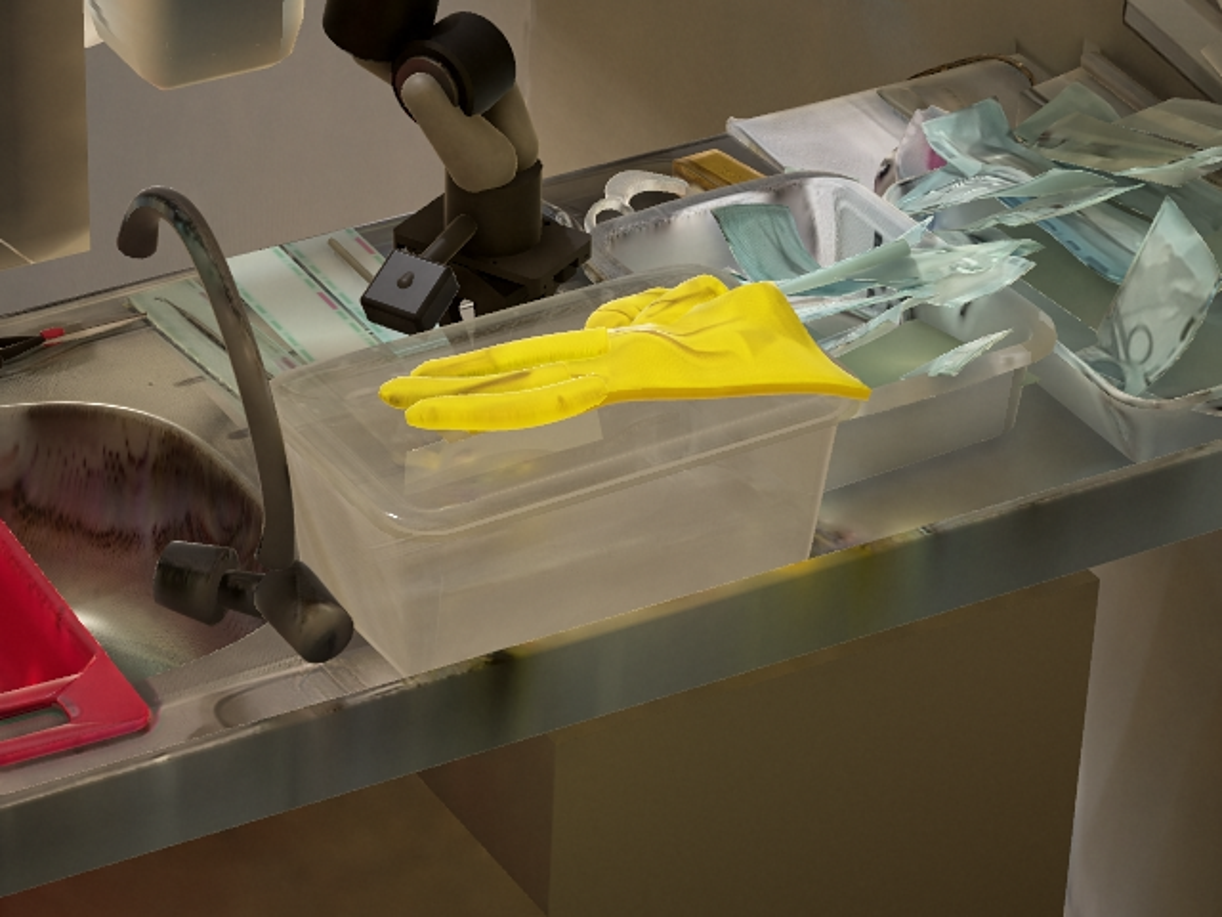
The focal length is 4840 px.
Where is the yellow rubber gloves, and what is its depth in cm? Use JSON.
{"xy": [669, 327], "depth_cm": 267.1}
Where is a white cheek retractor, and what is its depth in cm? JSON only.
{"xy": [648, 180], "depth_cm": 310.8}
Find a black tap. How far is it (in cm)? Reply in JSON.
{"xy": [294, 608], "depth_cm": 251.8}
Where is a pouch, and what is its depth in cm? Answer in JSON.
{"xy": [959, 142], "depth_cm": 303.2}
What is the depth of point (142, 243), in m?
2.581
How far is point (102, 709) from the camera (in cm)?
259.1
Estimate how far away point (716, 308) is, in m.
2.696
